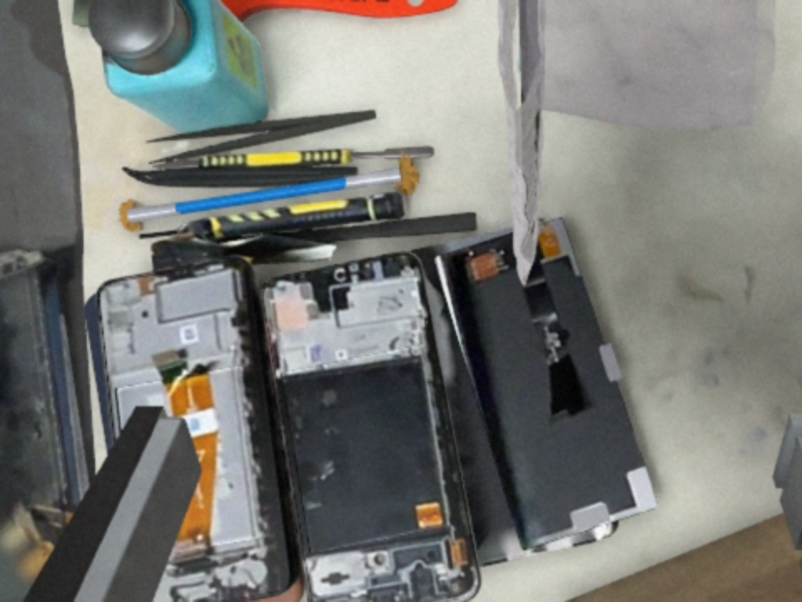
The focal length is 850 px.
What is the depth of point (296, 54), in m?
0.446
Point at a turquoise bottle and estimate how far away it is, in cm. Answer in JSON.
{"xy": [211, 79], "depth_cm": 37.4}
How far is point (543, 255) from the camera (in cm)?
40.6
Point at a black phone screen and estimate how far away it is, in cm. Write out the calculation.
Position in the image: (547, 325)
Opposite edges: (502, 235), (591, 528)
Apparent span = sqrt((591 - 502)**2 + (528 - 235)**2) = 306 px
Actual span ~ 14.3 cm
Depth = focal length * actual span / apparent span = 850 * 14.3 / 306 = 39.7 cm
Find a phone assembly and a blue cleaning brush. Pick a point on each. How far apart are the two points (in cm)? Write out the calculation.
Phone assembly: pixel (371, 350), depth ~ 38.0 cm
Blue cleaning brush: pixel (136, 216), depth ~ 42.9 cm
Gap in the image plane ~ 14.3 cm
Depth gap = 42.9 - 38.0 = 4.9 cm
Distance = sqrt(gap in the image plane**2 + depth gap**2) = sqrt(14.3**2 + 4.9**2) = 15.1 cm
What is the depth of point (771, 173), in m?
0.428
